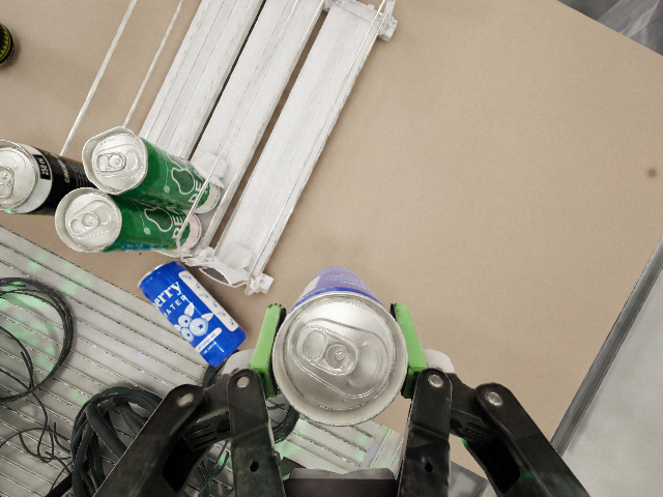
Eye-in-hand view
depth from camera for the water can at 356,341
Tell me briefly.
I'd say 10.3 centimetres.
For this image, determine the depth of the spot at pixel 74,366. Tell me briefly.
It's roughly 49.2 centimetres from the lens.
is the thick cable coil at 79,490 closer than 100 centimetres to the camera
yes
